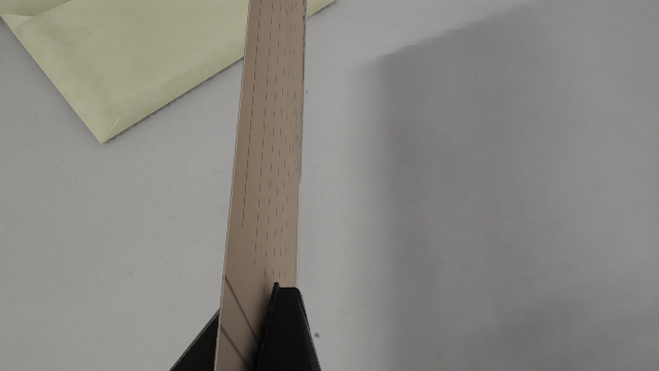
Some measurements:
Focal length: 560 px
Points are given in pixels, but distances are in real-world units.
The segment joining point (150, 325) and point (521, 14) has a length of 24.7 centimetres.
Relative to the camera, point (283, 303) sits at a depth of 8.1 centimetres.
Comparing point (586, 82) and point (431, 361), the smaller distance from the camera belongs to point (431, 361).
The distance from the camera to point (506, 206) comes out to 25.0 centimetres.
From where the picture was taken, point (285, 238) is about 12.5 centimetres away.
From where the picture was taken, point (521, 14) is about 30.8 centimetres away.
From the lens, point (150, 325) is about 22.5 centimetres away.
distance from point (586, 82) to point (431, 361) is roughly 16.5 centimetres
